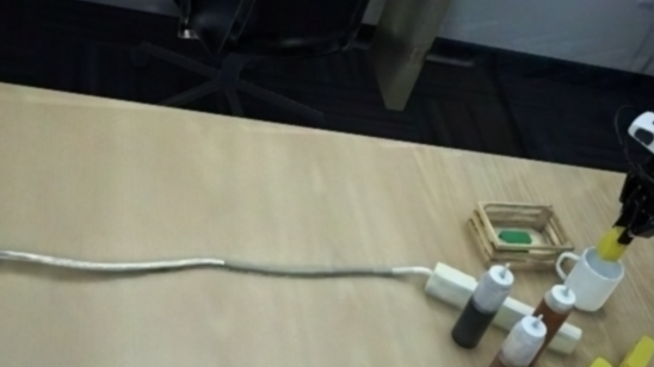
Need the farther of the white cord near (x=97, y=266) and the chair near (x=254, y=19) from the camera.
chair
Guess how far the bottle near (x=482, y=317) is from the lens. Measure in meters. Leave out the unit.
1.55
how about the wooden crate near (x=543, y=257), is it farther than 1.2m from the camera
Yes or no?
yes
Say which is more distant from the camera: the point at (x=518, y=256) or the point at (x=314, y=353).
point at (x=518, y=256)
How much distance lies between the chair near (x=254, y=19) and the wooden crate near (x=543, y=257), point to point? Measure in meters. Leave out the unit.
1.07
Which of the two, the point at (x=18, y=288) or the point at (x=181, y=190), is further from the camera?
point at (x=181, y=190)
